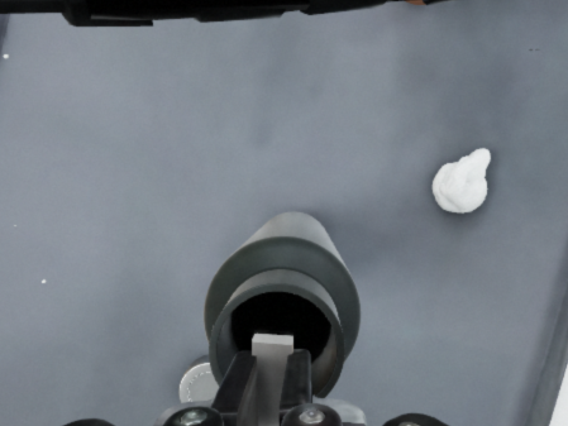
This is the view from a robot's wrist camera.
Less than 76 centimetres between the lens and point (318,43)? Return a boolean.
Answer:
True
Point (133,224) is it farther from camera than point (267,245)? Return a boolean.
Answer:
True
Depth reading at point (504,18) in cm?
Answer:
38.4 centimetres.
What is the direct line distance between point (47,187) and point (504,18) in cm?
Answer:
47.4 centimetres.
